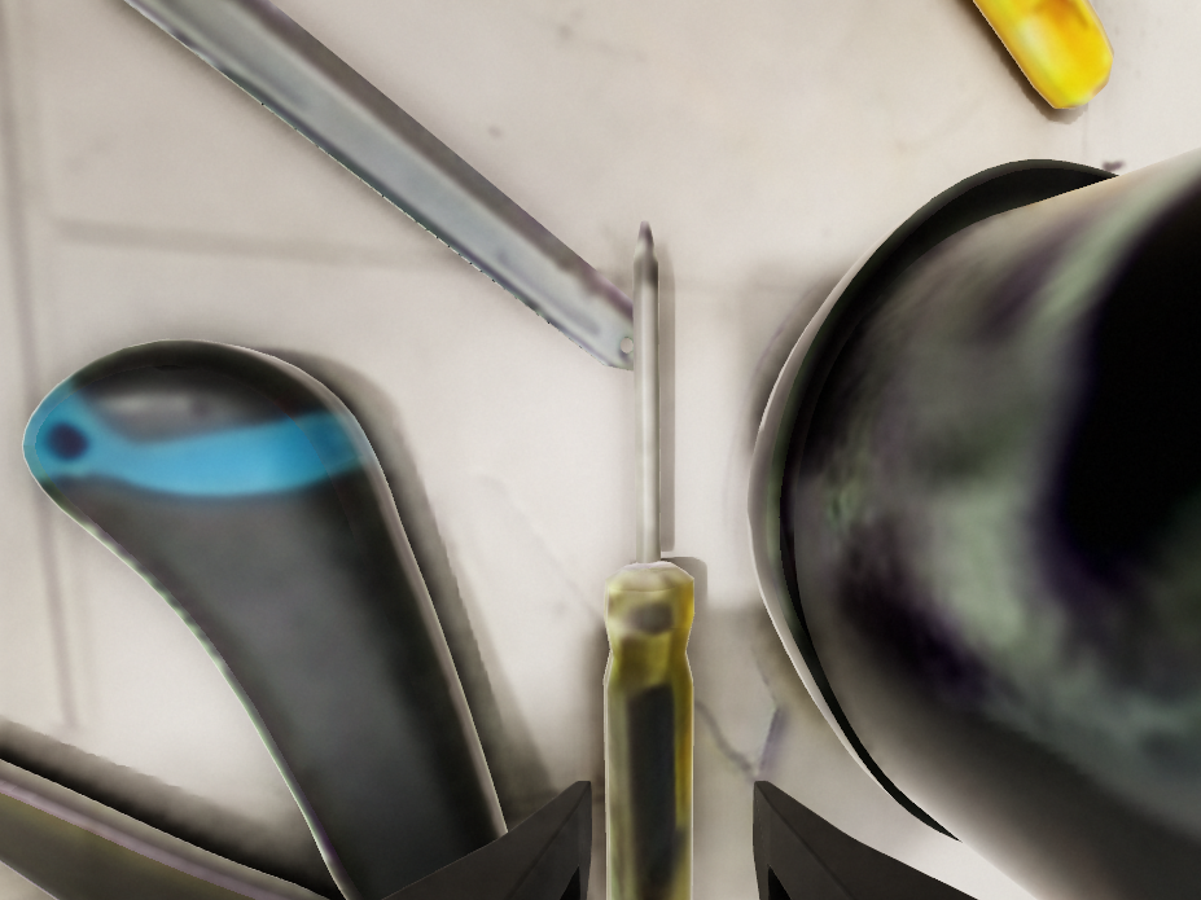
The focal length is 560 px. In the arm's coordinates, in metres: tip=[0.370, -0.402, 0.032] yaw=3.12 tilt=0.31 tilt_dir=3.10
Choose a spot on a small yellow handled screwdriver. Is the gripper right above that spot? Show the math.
Small yellow handled screwdriver: pixel (636, 782)
Where the gripper would land: (656, 779)
Error right in the image ≈ -0.004 m
Error up in the image ≈ -0.001 m
Image right, in the arm's axes = (cos(yaw), sin(yaw)) = (cos(3.12), sin(3.12)) = (-1.000, 0.022)
Image up, in the arm's axes = (-sin(yaw), cos(yaw)) = (-0.022, -1.000)
Move = error right × image right + error up × image up = -0.004 × (-1.000, 0.022) + (-0.001) × (-0.022, -1.000) = (0.004, 0.001) m
Goal = tip + move = (0.370, -0.402) + (0.004, 0.001) = (0.374, -0.401) m
Distance to move = √(0.004² + 0.001²) = 0.004 m
Lined up (within 0.02 m)? 0.004 < 0.02, so yes
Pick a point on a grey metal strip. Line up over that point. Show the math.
Grey metal strip: pixel (393, 170)
Where the gripper would land: (656, 779)
Error right in the image ≈ -0.048 m
Error up in the image ≈ 0.122 m
Image right, in the arm's axes = (cos(yaw), sin(yaw)) = (cos(3.12), sin(3.12)) = (-1.000, 0.022)
Image up, in the arm's axes = (-sin(yaw), cos(yaw)) = (-0.022, -1.000)
Move = error right × image right + error up × image up = -0.048 × (-1.000, 0.022) + 0.122 × (-0.022, -1.000) = (0.045, -0.123) m
Goal = tip + move = (0.370, -0.402) + (0.045, -0.123) = (0.415, -0.525) m
Distance to move = √(0.045² + (-0.123)²) = 0.131 m
Already lined up (within 0.02 m)? 0.131 ≥ 0.02, so no
